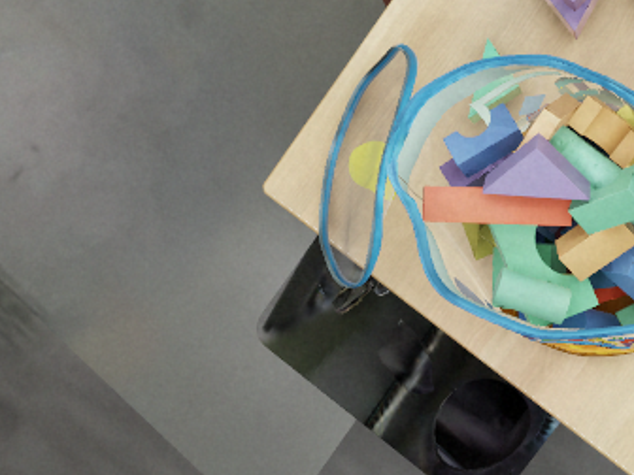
- Looking at this photo, is the orange brick at 593,247 or the surface at 542,415 farther from where the picture was taken?
- The surface at 542,415
- From the orange brick at 593,247, how far is the red beam at 553,212?
- ~5.4 cm
- How far does the surface at 546,462 lie from the point of view of this shot?
- ~200.8 cm
- Which has more distance from the camera: the blue block at 631,272 or the surface at 263,440?
- The surface at 263,440
- Give me the range from the camera to the blue arch at 487,144.
- ~88.7 cm
- need distance the blue block at 631,272 to the blue arch at 487,144
- ~19.3 cm
- Work out how far the surface at 338,394 is from the camera's viewpoint.
- ~165.1 cm
